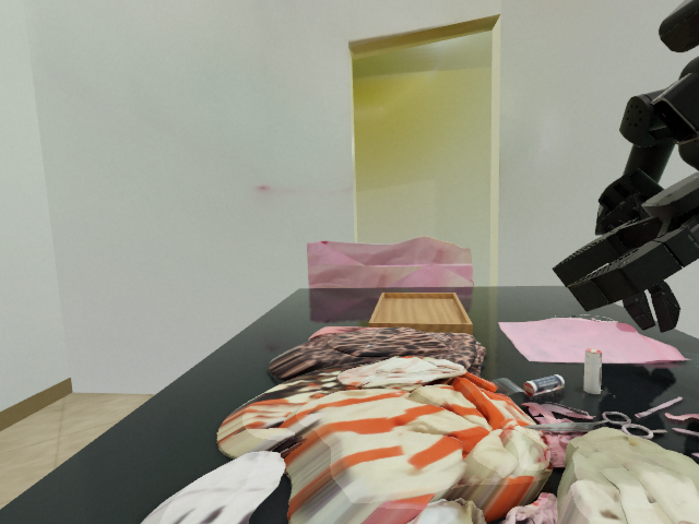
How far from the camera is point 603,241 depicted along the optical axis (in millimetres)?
420

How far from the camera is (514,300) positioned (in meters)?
1.096

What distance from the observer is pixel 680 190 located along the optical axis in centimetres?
33.8

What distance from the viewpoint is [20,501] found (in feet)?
1.159

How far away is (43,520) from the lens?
12.97 inches

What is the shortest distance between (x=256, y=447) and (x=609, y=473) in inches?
13.19

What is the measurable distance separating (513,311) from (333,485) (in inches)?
31.18

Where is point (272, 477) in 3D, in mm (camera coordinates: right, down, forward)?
(-70, 196, 341)

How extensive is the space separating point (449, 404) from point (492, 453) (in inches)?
3.75

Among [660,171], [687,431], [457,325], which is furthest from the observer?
[660,171]

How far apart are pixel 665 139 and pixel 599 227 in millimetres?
254

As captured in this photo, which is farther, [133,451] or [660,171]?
[660,171]

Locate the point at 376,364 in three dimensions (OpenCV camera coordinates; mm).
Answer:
(40, 152, 554)

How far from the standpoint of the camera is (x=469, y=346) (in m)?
0.634

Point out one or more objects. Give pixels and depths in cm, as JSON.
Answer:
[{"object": "silver scissors", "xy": [561, 426], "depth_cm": 41.8}, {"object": "pink fabric", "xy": [542, 340], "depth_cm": 74.3}]

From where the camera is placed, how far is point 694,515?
0.278 m

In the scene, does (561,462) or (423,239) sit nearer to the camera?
(561,462)

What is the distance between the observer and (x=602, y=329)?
733 millimetres
